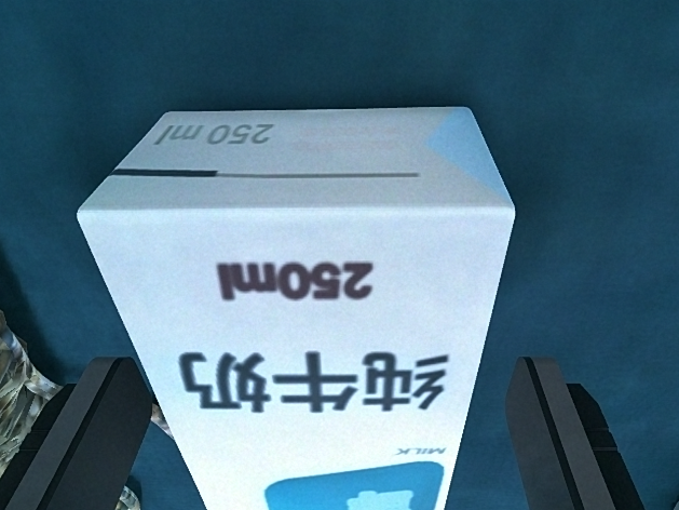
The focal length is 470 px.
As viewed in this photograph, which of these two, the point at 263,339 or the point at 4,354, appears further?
the point at 4,354

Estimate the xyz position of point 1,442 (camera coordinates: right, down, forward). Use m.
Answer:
(-0.093, 0.052, 0.136)

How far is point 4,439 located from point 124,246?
0.334 feet

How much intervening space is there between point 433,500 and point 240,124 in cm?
10.3

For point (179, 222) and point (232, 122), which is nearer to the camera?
point (179, 222)

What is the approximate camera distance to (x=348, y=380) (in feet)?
0.296

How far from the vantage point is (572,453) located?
0.266ft

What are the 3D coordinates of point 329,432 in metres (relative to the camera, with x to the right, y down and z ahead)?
(-0.002, 0.038, 0.101)

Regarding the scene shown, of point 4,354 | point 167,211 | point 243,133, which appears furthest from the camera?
point 4,354

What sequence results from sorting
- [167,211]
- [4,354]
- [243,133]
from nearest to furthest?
[167,211], [243,133], [4,354]

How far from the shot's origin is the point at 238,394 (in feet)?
0.308

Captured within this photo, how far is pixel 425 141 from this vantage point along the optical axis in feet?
0.277

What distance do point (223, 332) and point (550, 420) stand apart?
0.204ft

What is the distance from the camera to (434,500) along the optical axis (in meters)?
0.121

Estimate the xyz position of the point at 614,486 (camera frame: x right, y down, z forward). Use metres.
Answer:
(0.048, 0.041, 0.080)

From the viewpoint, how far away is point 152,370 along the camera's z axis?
9.1cm

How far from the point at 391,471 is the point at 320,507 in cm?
2.5

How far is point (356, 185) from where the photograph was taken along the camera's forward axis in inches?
2.87

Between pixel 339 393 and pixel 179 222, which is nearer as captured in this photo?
pixel 179 222

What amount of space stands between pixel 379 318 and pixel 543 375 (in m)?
0.040

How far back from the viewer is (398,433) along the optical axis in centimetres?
10.1

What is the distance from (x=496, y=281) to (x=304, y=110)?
0.052 metres

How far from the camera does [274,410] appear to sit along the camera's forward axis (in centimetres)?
9.7
